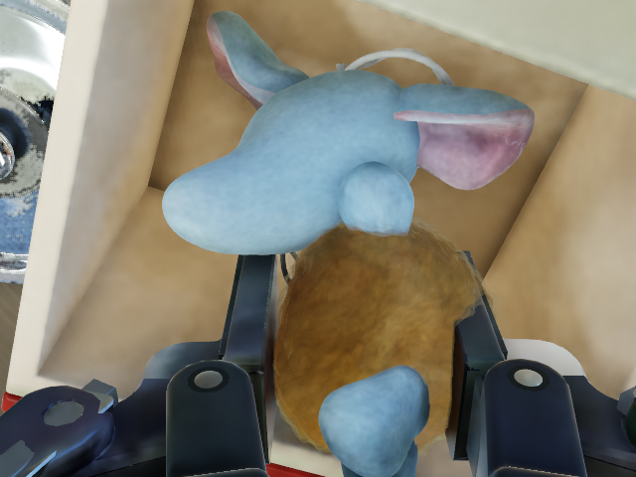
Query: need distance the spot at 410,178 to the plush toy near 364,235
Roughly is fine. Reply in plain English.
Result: The direct distance between the spot at 410,178 and the plush toy near 364,235 works out to 2 centimetres.
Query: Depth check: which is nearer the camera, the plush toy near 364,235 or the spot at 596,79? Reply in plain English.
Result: Looking at the plush toy near 364,235 and the spot at 596,79, what sits nearer the lens is the spot at 596,79.
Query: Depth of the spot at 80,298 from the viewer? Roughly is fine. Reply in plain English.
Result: In camera coordinates, the spot at 80,298 has a depth of 16 centimetres.
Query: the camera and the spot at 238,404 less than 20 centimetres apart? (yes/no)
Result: yes
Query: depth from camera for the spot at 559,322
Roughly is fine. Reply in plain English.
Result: The distance between the lens and the spot at 559,322 is 17 centimetres.
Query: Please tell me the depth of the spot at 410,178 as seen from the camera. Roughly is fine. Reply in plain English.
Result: Measured from the camera, the spot at 410,178 is 14 centimetres away.
